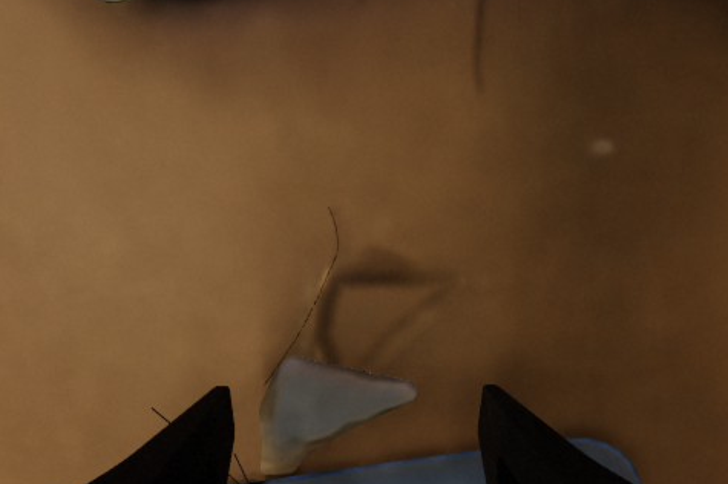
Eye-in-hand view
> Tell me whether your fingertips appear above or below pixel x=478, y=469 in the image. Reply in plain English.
In the image, the fingertips are above pixel x=478, y=469.
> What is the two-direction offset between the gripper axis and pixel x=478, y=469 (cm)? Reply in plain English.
Pointing the fingers straight at pixel x=478, y=469 calls for a shift of 3cm right and 3cm down.
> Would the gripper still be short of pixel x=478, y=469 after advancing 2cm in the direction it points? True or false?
False
